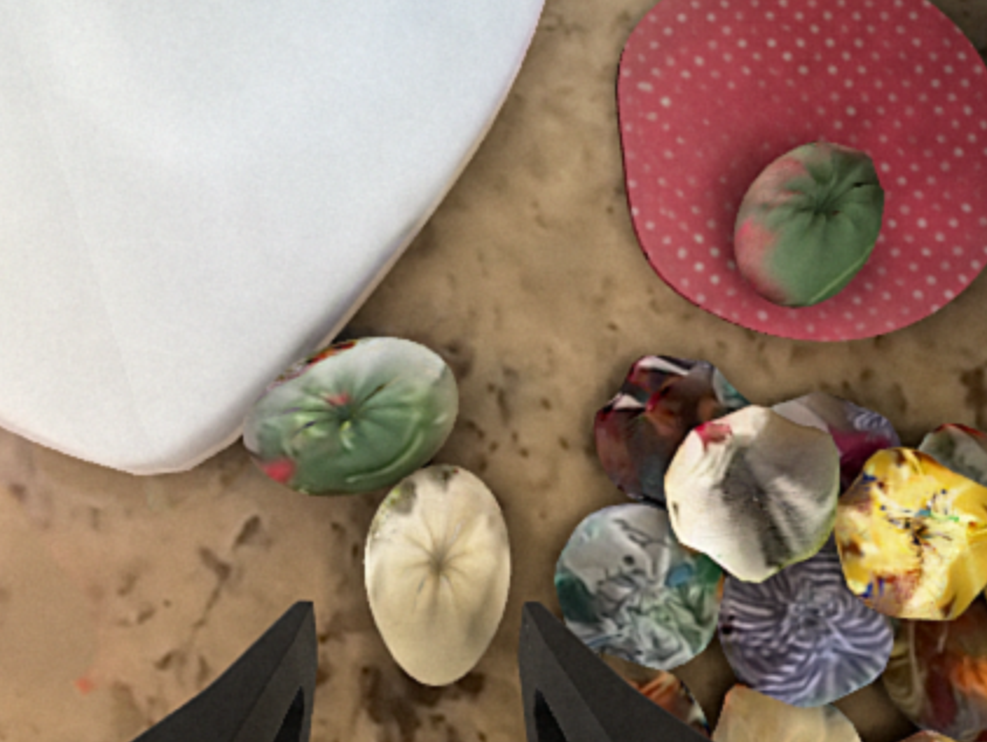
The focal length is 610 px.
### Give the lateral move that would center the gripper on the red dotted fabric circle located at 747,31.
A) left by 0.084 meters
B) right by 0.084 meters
B

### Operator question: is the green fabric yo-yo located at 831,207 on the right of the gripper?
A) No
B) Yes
B

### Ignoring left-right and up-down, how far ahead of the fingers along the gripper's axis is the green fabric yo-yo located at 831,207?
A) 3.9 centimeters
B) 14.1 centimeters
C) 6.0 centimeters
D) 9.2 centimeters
C

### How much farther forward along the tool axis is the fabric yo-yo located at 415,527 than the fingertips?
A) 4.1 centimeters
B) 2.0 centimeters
B

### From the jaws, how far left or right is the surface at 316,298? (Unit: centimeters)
left by 2.0 centimeters

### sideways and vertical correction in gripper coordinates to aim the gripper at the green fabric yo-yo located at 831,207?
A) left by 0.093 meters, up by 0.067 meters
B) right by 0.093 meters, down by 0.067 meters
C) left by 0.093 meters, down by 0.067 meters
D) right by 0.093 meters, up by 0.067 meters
D

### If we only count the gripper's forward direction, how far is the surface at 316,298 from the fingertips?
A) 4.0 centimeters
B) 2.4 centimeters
A

